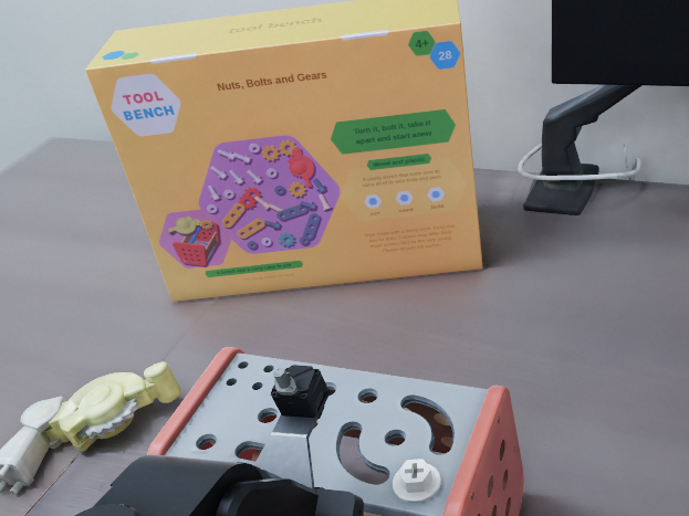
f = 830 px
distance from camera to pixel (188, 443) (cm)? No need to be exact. Close to 63cm.
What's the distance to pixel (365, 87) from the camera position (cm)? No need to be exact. The camera is 87cm from pixel (365, 87).
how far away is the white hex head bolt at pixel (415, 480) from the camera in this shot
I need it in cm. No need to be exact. It's about 54cm away.
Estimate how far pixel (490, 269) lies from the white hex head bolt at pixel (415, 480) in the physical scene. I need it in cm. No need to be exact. Best guess: 49cm.
